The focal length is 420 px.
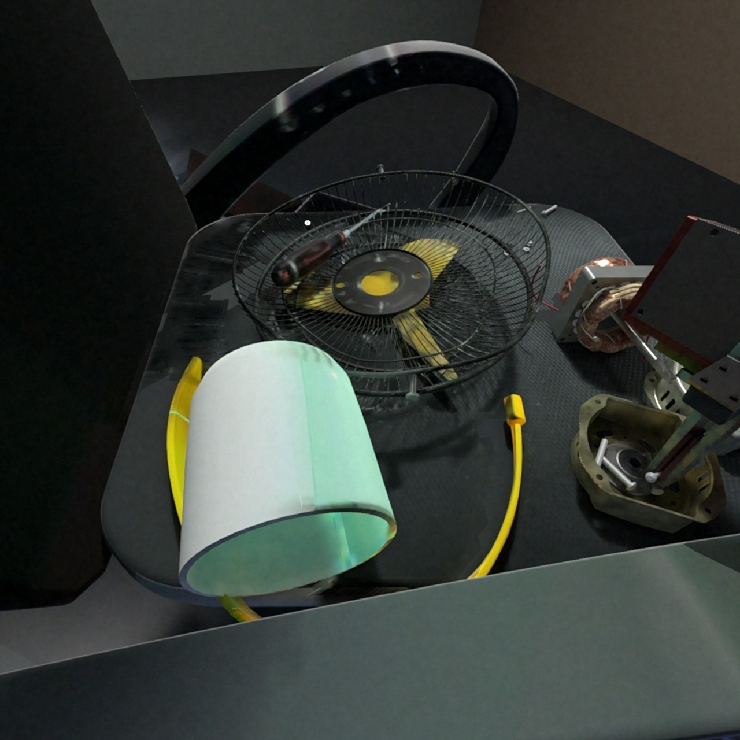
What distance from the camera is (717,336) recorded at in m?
0.25

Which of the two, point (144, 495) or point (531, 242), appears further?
point (531, 242)

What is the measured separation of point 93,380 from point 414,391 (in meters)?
0.24

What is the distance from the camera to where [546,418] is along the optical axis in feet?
1.16

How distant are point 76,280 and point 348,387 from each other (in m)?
0.23

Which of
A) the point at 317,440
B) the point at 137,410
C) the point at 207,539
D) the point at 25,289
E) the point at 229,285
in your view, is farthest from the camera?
the point at 229,285

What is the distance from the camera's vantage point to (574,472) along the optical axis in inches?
12.64

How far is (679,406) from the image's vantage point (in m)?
0.35

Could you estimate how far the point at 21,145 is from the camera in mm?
277

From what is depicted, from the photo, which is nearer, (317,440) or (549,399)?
(317,440)

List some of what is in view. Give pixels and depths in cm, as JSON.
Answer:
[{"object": "wire fan guard", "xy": [473, 374], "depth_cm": 33.4}, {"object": "fan component", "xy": [358, 298], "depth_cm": 40.9}, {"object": "steel rotor shaft", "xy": [666, 376], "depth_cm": 33.7}, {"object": "screwdriver", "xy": [301, 269], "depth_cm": 40.6}, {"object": "pale hollow cylinder", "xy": [247, 535], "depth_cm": 27.0}]

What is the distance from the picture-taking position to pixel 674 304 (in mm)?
267

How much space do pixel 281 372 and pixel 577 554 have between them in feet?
0.76

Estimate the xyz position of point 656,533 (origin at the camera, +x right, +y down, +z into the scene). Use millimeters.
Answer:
(201, 115, 292)

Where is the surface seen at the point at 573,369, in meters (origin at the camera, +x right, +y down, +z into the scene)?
(0.191, 0.000, 0.391)

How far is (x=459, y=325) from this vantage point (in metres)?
0.41

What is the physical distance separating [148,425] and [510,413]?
0.944ft

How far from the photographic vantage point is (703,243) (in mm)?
252
